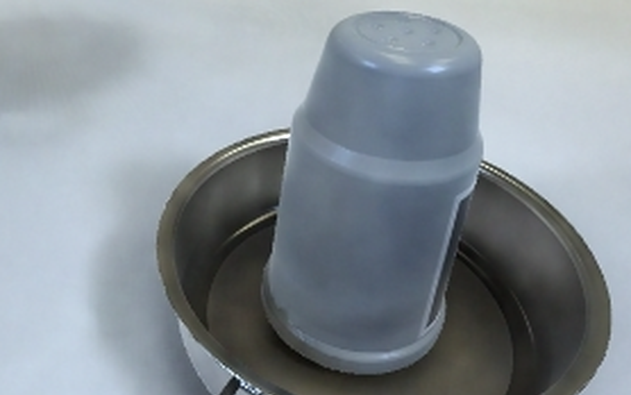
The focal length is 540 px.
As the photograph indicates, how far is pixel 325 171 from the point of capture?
10.1 cm

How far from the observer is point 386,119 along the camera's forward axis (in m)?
0.094

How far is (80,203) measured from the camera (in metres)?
0.165

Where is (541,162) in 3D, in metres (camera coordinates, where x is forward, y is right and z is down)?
(0.214, 0.083, -0.014)

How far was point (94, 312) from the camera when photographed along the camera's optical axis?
0.133 m

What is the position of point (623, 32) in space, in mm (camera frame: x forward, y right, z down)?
(345, 182, -100)

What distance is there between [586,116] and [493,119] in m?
0.043

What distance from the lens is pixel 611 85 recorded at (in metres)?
0.279

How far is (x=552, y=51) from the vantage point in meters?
0.310

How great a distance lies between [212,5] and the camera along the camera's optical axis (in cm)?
32.5

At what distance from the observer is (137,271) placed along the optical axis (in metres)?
0.145

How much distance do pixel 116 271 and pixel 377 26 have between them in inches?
3.70

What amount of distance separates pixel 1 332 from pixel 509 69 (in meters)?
0.254

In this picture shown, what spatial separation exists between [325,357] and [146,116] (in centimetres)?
13.1
